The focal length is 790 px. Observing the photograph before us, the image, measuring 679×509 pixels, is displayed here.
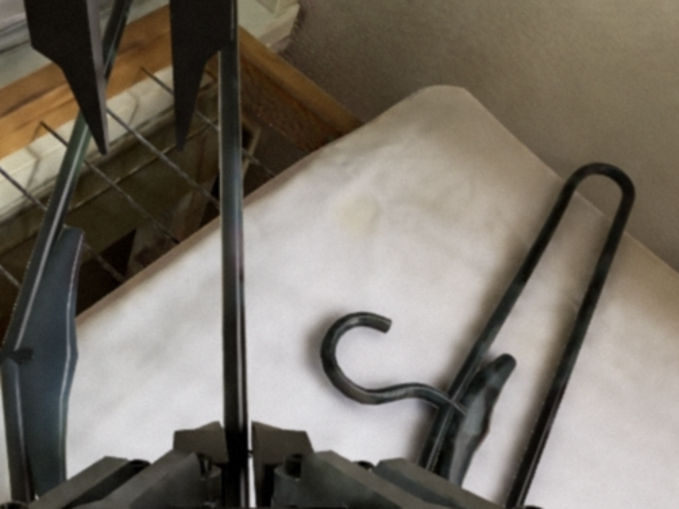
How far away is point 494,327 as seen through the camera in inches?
15.44

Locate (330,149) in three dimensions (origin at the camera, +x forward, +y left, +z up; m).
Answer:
(0.445, 0.008, 0.056)

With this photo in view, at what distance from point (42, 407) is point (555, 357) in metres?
0.268

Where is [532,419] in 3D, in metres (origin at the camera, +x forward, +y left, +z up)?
(0.377, -0.085, -0.077)

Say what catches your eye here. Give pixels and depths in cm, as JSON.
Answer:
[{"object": "dark hanger", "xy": [42, 320], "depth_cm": 22.7}, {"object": "black plastic hanger", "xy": [463, 430], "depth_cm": 35.1}]

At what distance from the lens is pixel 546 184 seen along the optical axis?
492 millimetres

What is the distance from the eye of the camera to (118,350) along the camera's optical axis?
319 mm

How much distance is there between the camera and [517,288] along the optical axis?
0.413m

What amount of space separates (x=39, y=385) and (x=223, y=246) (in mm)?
72

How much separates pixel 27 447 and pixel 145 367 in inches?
4.36

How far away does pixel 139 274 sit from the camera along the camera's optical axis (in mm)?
353

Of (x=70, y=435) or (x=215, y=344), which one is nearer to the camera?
(x=70, y=435)

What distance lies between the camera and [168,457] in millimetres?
143

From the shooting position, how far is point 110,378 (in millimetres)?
310

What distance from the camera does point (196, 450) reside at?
17.4 cm

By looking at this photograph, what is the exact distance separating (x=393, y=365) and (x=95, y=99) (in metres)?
0.225
